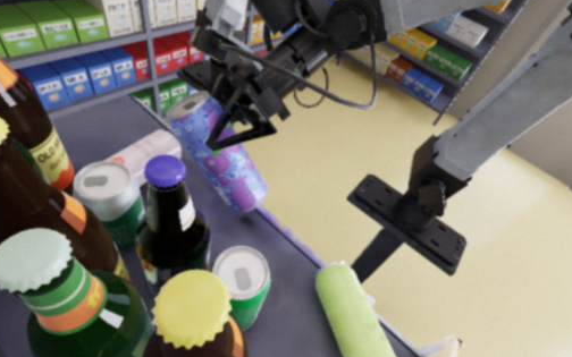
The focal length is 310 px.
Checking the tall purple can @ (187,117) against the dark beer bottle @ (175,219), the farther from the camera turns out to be the tall purple can.
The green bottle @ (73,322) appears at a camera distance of 7.1 inches.
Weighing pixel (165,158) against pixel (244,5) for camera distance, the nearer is pixel (165,158).
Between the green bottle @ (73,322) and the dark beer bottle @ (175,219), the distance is 4.0 inches.
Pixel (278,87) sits 14.9 inches from the camera.
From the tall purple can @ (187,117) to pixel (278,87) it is 4.5 inches.
